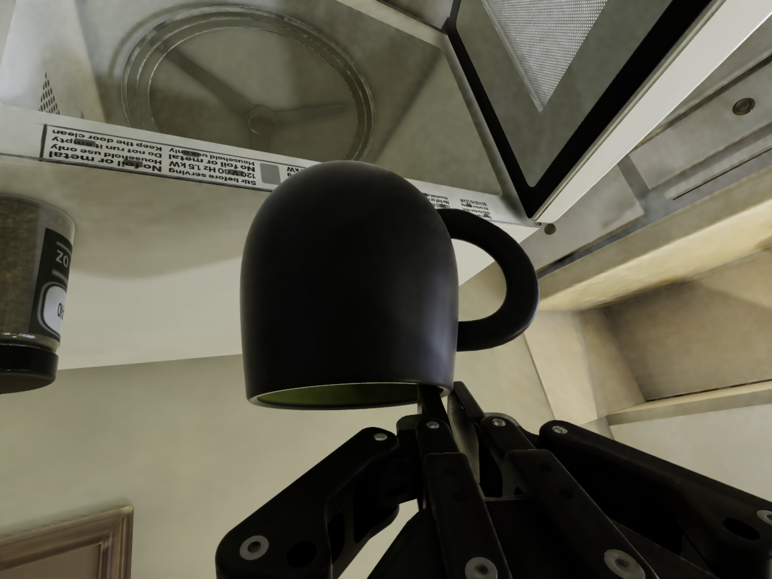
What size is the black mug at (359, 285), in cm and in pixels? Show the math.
Physical span ≈ 13.2 cm
Edge pixels: (240, 285), (539, 285)
Span in the image = 539 - 240 = 299 px
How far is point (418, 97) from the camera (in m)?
0.459
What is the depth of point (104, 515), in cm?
43.8
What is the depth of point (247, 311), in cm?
14.0
